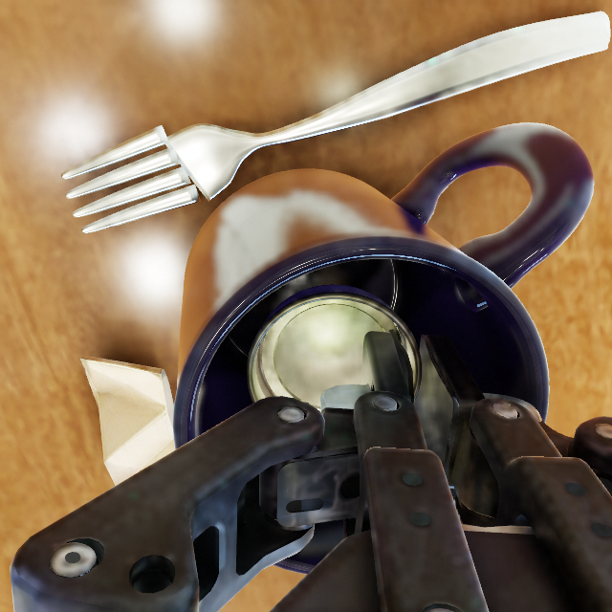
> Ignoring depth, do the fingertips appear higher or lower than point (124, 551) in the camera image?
Higher.
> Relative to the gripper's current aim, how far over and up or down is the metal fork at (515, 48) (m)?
Right by 0.042m / up by 0.078m.
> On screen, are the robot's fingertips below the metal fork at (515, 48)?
Yes.
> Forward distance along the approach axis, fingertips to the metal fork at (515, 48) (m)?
~0.065m.
